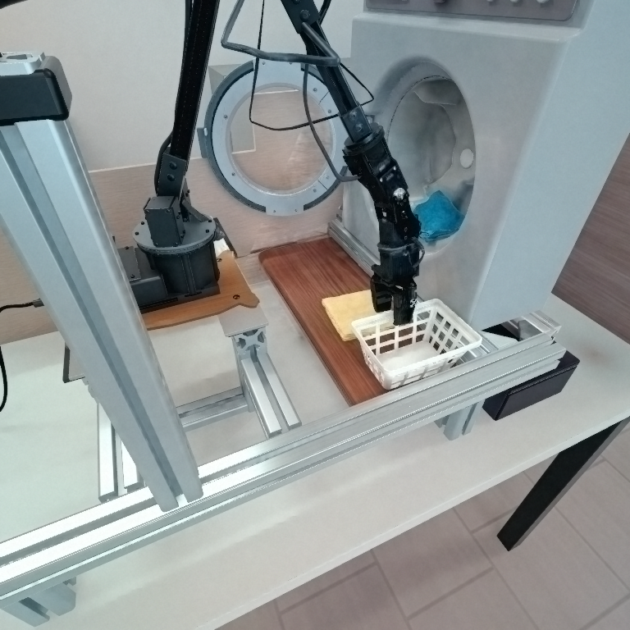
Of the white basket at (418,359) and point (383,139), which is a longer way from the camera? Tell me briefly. The white basket at (418,359), I'd say.
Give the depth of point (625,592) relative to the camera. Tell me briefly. 1078 millimeters, roughly.
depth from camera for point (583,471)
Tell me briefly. 879 millimeters, roughly.
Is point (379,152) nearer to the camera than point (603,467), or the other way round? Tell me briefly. point (379,152)
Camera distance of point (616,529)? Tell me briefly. Looks like 1204 millimeters.
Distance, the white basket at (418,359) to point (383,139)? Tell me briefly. Roughly 303 millimeters.
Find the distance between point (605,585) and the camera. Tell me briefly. 1091 millimeters or so.
